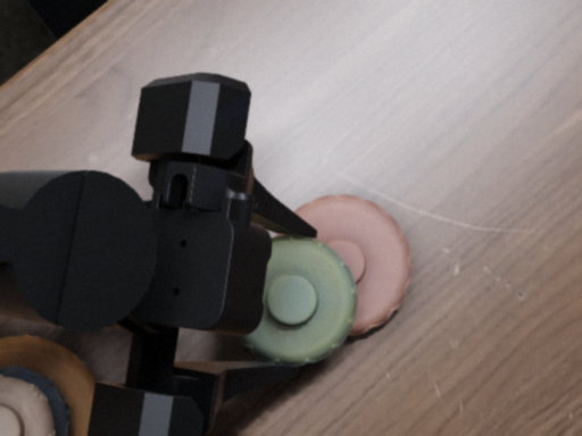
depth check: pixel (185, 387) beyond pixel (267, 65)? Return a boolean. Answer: false
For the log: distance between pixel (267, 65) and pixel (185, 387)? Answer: Approximately 208 millimetres.
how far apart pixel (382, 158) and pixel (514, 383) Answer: 142 millimetres or so.
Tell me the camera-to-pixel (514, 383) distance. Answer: The camera is 654 millimetres from pixel (514, 383).
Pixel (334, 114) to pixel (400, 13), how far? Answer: I get 69 millimetres.
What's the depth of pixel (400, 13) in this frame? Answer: 675 millimetres.
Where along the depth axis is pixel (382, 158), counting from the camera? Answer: Roughly 667 millimetres from the viewpoint.
